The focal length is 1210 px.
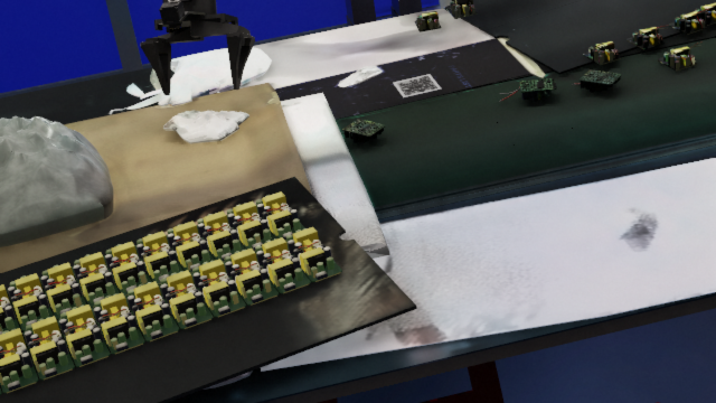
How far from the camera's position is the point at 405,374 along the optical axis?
3.920ft

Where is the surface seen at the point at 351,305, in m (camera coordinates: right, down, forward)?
(-0.006, 0.105, 1.232)

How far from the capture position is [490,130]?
5.231 ft

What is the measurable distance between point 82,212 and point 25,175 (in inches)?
3.48

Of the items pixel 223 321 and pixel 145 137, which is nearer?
pixel 223 321

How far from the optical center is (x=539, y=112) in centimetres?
162.0

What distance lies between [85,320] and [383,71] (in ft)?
2.324

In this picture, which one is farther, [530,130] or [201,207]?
[530,130]

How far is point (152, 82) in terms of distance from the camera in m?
1.883

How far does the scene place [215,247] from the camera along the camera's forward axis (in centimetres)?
133.9

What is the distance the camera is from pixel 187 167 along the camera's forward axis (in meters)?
1.599

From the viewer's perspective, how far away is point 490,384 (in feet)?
6.786

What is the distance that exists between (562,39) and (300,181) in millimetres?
537

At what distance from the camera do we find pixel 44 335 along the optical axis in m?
1.232

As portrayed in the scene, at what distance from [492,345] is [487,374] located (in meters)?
0.885

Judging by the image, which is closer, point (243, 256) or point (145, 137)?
point (243, 256)

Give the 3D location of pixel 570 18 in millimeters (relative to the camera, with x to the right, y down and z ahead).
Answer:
(327, -282, 1868)
